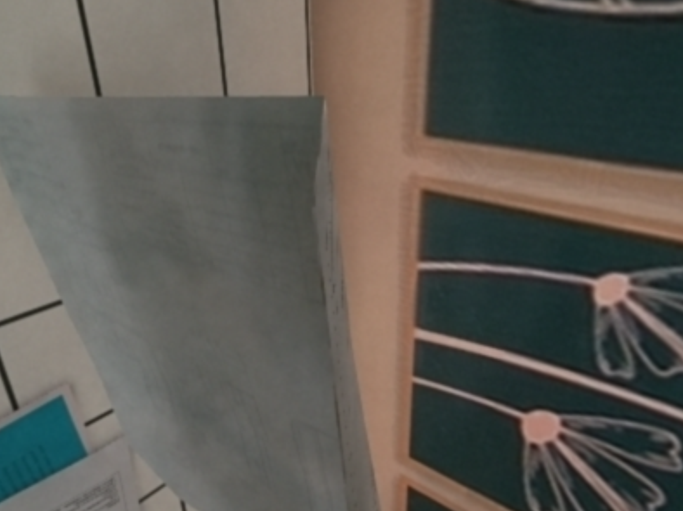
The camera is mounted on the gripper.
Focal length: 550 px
Which is more close to camera, the surface at (420,186) or the surface at (309,376)? Tell me briefly. Answer: The surface at (309,376) is in front.
Which lies at a shorter distance from the camera: the surface at (578,470) or the surface at (163,347)? Tell me briefly. Answer: Looks like the surface at (163,347).
From this vantage point, how far off is the surface at (543,468)? Tell me briefly. Answer: Somewhere near 0.481 m.
Is the surface at (524,184) more than 0.8 m from where the picture was taken? (yes/no) Answer: no
How far is the surface at (163,347) to the surface at (524,184)? Tell me briefly. Answer: Looks like 0.301 m.
Estimate the distance that separates the surface at (236,2) and the surface at (543,468). Tell me briefly. Answer: The distance is about 0.467 m.
Give the depth of the surface at (236,2) relative to the camera. Tell me briefly. Answer: That's 0.427 m.
Quick check: how far is the surface at (420,186) from the surface at (309,376)? Tell me briefly. Answer: Roughly 0.348 m.
